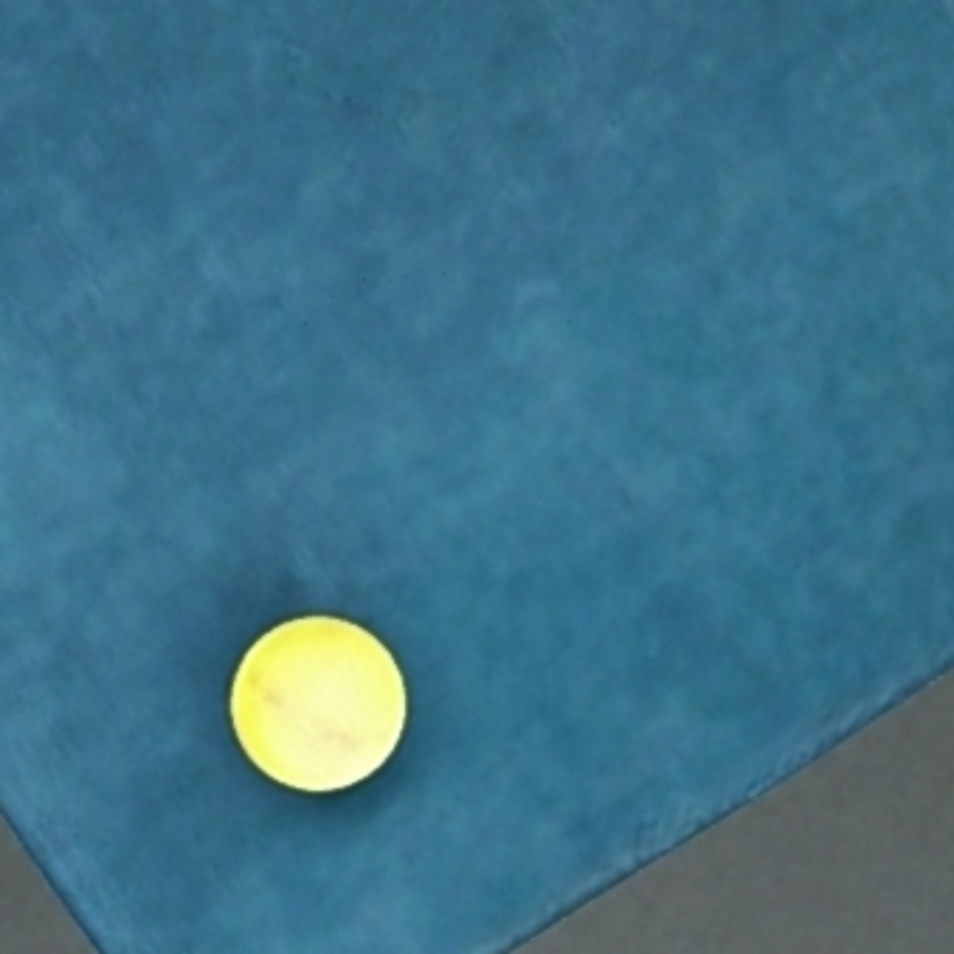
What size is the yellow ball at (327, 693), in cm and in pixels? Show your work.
Actual size ≈ 6.3 cm
Opposite edges: (256, 765), (379, 641)
Size in pixels = √((379 − 256)² + (765 − 641)²) = 175 px
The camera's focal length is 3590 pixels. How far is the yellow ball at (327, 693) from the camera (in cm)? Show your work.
Depth = focal length × actual size / size in pixels = 3590 × 6.3 / 175 = 129.2 cm
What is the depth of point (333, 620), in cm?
130.2
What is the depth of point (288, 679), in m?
1.280
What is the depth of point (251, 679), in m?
1.289
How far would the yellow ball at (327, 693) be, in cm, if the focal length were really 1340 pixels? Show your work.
Depth = focal length × actual size / size in pixels = 1340 × 6.3 / 175 = 48.2 cm
